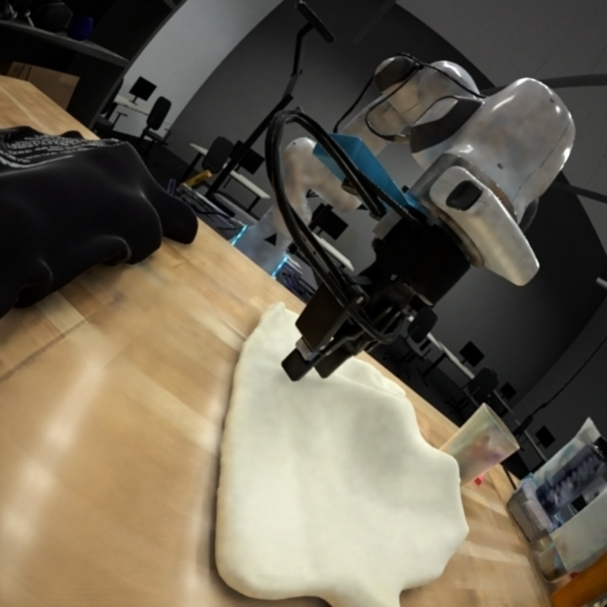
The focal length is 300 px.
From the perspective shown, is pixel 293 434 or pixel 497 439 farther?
pixel 497 439

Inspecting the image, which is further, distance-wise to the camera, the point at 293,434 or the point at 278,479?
the point at 293,434

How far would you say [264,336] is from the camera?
336mm

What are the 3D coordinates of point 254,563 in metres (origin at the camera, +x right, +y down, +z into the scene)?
(-0.024, 0.128, 0.111)

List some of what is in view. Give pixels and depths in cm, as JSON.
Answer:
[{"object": "translucent cup", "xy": [481, 445], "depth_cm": 36.0}, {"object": "dark blue-grey container", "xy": [574, 484], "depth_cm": 38.5}, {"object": "grey plastic container", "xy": [519, 502], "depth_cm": 44.9}]

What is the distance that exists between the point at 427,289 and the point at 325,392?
14.1 centimetres

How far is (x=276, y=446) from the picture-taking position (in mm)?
204

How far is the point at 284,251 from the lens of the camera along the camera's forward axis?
84.8 centimetres

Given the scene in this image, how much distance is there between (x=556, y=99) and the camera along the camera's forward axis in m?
0.143

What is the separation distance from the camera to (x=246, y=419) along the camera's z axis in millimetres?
216

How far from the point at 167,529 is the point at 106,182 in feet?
0.959

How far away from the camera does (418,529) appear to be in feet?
0.657

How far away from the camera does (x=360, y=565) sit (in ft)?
0.466

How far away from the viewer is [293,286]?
3.022 ft

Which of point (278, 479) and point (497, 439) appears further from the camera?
point (497, 439)

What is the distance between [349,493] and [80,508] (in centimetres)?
19.4

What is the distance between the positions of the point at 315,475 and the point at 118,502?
0.140m

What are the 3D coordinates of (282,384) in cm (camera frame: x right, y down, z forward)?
(-1.9, 7.4, 27.0)
